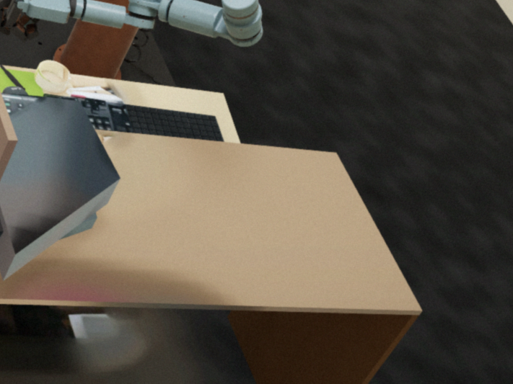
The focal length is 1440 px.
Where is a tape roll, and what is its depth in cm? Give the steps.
Position in the image: (53, 86)
Edges: (36, 68), (67, 84)
Size in the image = sqrt((67 - 36)^2 + (84 - 68)^2) = 35 px
Physical size ≈ 7.7 cm
Depth = focal length * physical size / size in the image = 1440 * 7.7 / 35 = 316.8 cm
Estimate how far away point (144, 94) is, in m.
3.346
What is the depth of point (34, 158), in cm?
282.8
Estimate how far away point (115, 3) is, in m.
3.651
